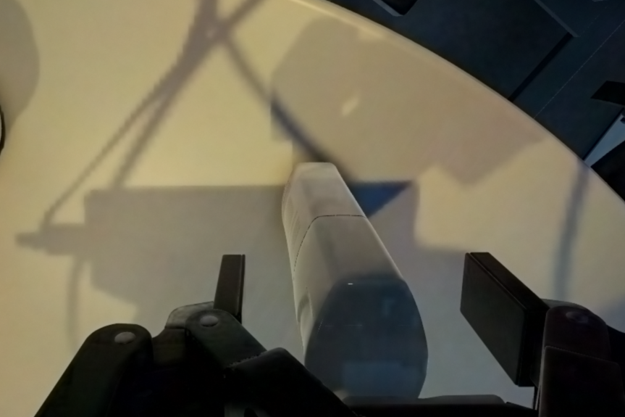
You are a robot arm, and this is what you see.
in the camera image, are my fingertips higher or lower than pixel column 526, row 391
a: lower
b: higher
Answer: b
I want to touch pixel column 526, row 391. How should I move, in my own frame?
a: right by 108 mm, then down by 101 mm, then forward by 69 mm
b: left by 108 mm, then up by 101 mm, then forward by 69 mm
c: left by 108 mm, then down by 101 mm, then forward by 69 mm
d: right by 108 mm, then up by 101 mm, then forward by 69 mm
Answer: a
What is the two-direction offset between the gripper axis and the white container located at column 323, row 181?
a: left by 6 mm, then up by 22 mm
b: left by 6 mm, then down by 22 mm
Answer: a
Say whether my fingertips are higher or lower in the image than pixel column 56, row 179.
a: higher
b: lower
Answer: b
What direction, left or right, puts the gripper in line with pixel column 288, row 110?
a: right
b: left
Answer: b
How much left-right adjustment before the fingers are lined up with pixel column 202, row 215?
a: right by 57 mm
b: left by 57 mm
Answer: b
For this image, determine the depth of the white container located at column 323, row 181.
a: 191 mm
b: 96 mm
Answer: a
